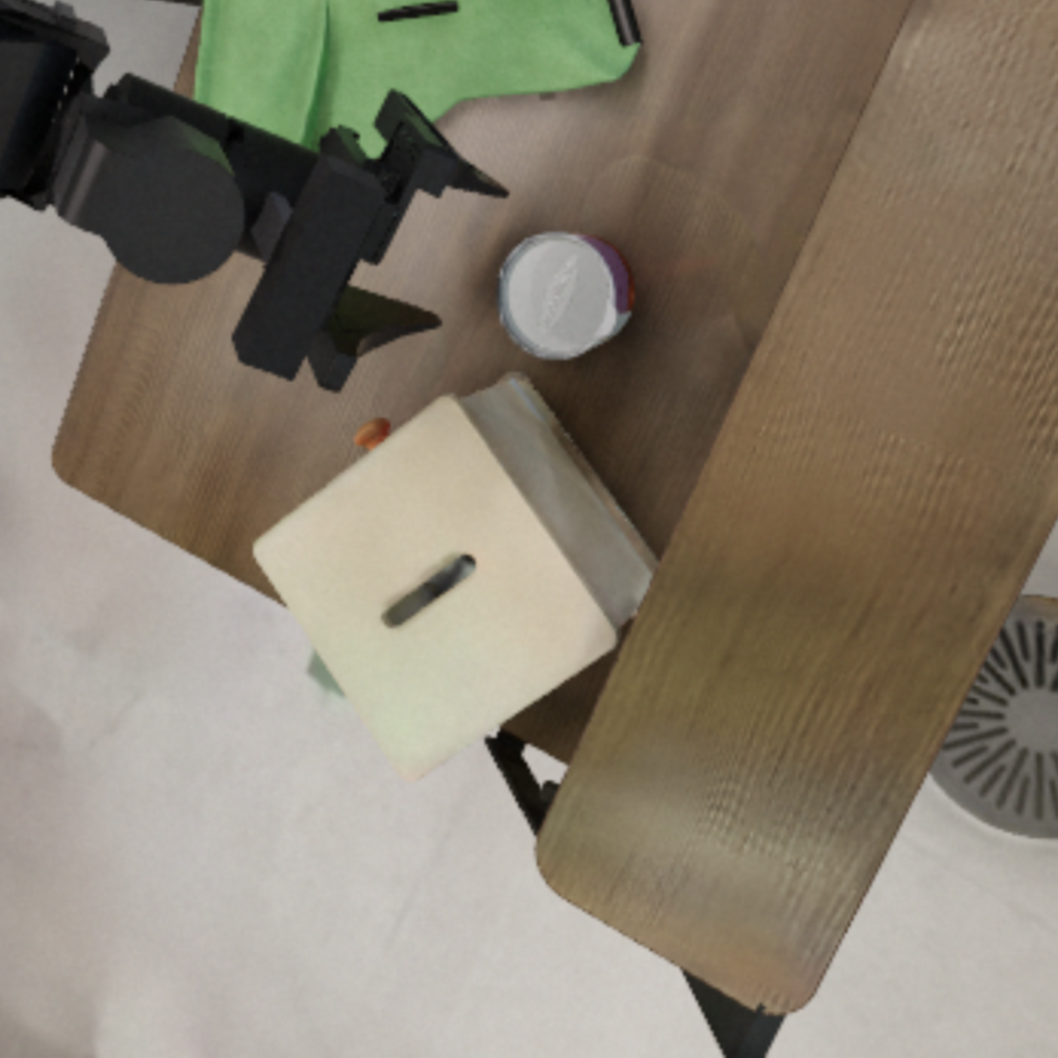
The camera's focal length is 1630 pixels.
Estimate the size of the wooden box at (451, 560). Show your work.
Real size: about 18.0 cm
Edge pixels: (317, 651), (591, 467)
Size in the image = sqrt((591 - 317)^2 + (651 - 467)^2) = 330 px
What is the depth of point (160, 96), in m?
0.71
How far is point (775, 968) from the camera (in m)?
0.76
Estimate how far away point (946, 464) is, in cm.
70.7
